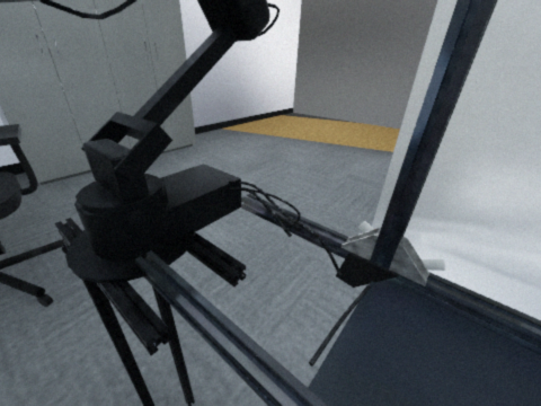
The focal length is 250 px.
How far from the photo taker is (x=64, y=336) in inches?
36.60

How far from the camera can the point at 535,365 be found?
21.0cm

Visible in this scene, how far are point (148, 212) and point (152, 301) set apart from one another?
1.020 metres

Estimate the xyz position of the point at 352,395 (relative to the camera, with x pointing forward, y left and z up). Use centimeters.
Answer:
(18.3, -5.8, -14.1)

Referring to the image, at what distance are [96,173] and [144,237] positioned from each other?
3.62 inches

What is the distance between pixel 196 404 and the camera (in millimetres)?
773

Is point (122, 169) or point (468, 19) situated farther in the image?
point (122, 169)

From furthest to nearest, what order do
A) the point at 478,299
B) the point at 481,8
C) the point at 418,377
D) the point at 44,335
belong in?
1. the point at 44,335
2. the point at 478,299
3. the point at 418,377
4. the point at 481,8

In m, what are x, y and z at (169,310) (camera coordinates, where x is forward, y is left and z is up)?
(0.548, 0.233, -0.245)

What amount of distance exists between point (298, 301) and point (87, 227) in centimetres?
102.8

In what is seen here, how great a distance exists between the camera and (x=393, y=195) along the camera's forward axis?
23.5cm

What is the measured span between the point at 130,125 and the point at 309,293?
1.102 meters

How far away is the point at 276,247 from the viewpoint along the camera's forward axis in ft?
4.773

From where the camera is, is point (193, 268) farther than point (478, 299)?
Yes

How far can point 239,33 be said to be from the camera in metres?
0.312

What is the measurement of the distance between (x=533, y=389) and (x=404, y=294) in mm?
101

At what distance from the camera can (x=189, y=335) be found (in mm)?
965

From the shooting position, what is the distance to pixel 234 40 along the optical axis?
30.7 cm

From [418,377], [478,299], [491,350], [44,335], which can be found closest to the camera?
[418,377]

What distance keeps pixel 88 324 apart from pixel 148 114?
3.676 ft

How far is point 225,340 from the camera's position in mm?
192

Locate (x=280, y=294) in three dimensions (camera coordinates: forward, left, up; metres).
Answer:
(1.160, -0.036, -0.434)
